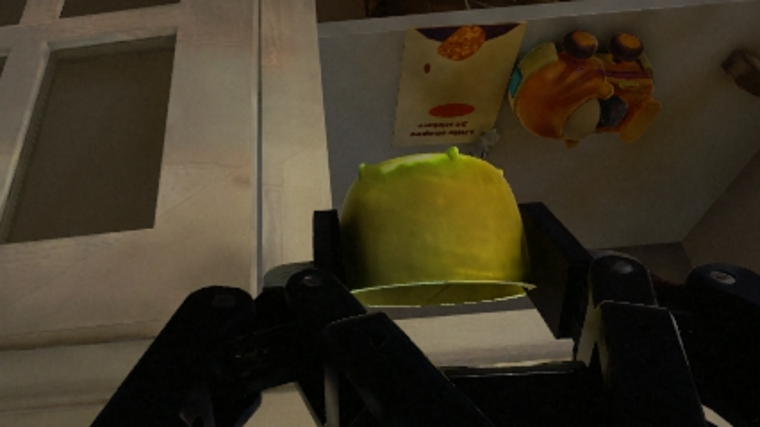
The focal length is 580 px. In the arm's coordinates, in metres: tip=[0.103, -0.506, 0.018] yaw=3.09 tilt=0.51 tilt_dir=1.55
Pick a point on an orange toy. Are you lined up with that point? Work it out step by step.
Orange toy: at (564, 95)
Where the gripper would land: (418, 200)
Offset right in the picture ≈ 0.189 m
Offset up in the picture ≈ -0.203 m (measured parallel to the ground, though from here the point appears above the landing spot)
Picture right, in the arm's axes = (cos(yaw), sin(yaw)) = (cos(3.09), sin(3.09)) = (-0.999, 0.052)
Picture up, in the arm's axes = (-sin(yaw), cos(yaw)) = (-0.052, -0.999)
Move = offset right × picture right + offset up × picture up = 0.189 × (-0.999, 0.052) + (-0.203) × (-0.052, -0.999) = (-0.178, 0.213) m
New position = tip + move = (0.103, -0.506) + (-0.178, 0.213) = (-0.075, -0.293) m
Length of the move = √((-0.178)² + 0.213²) = 0.278 m
Lined up (within 0.02 m)? 0.278 ≥ 0.02, so no
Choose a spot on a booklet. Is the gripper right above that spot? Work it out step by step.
Booklet: at (468, 68)
Where the gripper would land: (418, 200)
Offset right in the picture ≈ 0.117 m
Offset up in the picture ≈ -0.214 m (measured parallel to the ground, though from here the point appears above the landing spot)
Picture right, in the arm's axes = (cos(yaw), sin(yaw)) = (cos(3.09), sin(3.09)) = (-0.999, 0.052)
Picture up, in the arm's axes = (-sin(yaw), cos(yaw)) = (-0.052, -0.999)
Move = offset right × picture right + offset up × picture up = 0.117 × (-0.999, 0.052) + (-0.214) × (-0.052, -0.999) = (-0.106, 0.220) m
New position = tip + move = (0.103, -0.506) + (-0.106, 0.220) = (-0.003, -0.286) m
Length of the move = √((-0.106)² + 0.220²) = 0.244 m
Lined up (within 0.02 m)? 0.244 ≥ 0.02, so no
